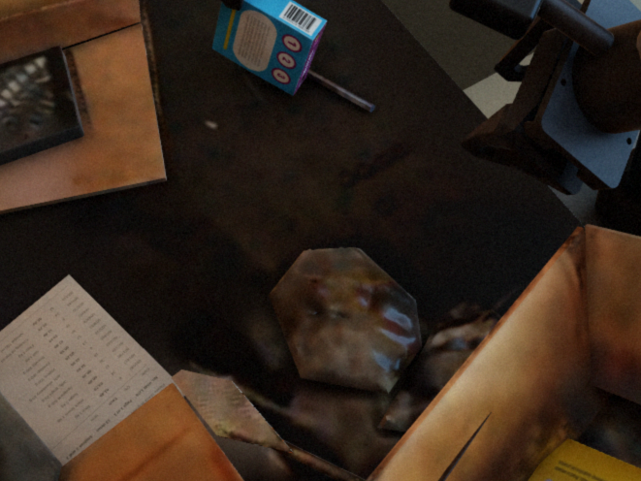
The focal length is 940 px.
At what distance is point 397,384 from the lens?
2.343 ft

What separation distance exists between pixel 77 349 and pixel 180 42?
1.099 feet

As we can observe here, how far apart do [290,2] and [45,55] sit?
0.261m

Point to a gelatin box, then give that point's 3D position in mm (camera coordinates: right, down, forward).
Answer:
(272, 54), at (-43, -165, 834)

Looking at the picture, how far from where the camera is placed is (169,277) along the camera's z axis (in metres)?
0.785

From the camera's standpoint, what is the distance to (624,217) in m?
1.026

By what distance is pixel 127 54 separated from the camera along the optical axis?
3.005ft

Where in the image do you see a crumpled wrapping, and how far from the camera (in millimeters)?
(343,298), 701 millimeters

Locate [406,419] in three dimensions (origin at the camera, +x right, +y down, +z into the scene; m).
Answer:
(0.062, 0.129, 0.683)

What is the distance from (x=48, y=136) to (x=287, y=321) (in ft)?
0.998

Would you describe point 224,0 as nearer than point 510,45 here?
Yes

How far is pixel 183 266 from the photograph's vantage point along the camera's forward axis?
79.0 cm

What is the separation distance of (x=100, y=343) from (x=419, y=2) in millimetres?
706

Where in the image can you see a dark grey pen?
[359,102]

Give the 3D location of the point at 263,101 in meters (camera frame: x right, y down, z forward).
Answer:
(-0.053, -0.130, 0.875)

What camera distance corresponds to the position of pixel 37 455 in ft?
1.968

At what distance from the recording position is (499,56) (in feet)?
4.736

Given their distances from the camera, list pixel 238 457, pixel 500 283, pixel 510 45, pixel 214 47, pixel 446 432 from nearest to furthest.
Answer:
pixel 446 432
pixel 238 457
pixel 500 283
pixel 214 47
pixel 510 45

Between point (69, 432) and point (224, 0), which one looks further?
point (224, 0)

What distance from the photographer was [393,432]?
695mm
